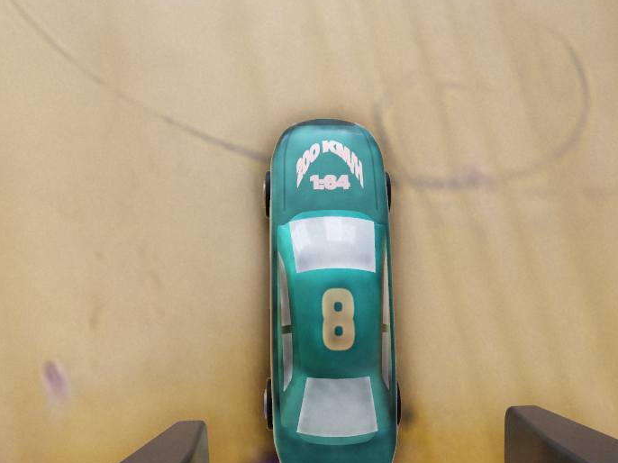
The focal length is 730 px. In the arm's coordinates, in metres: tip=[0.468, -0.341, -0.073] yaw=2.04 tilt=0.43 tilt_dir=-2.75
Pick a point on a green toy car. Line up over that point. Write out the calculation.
Green toy car: at (321, 376)
Spot straight below the gripper: (339, 437)
Gap right in the picture ~ -0.003 m
Gap up in the picture ~ 0.010 m
Picture right, in the arm's axes = (cos(yaw), sin(yaw)) = (cos(2.04), sin(2.04)) = (-0.452, 0.892)
Picture up, in the arm's axes = (-sin(yaw), cos(yaw)) = (-0.892, -0.452)
Move = gap right * picture right + gap up * picture up = -0.003 * (-0.452, 0.892) + 0.010 * (-0.892, -0.452) = (-0.008, -0.007) m
Goal = tip + move = (0.468, -0.341) + (-0.008, -0.007) = (0.460, -0.348) m
Length of the move = sqrt((-0.008)**2 + (-0.007)**2) = 0.011 m
Lined up to begin with (within 0.02 m)? 0.011 < 0.02, so yes
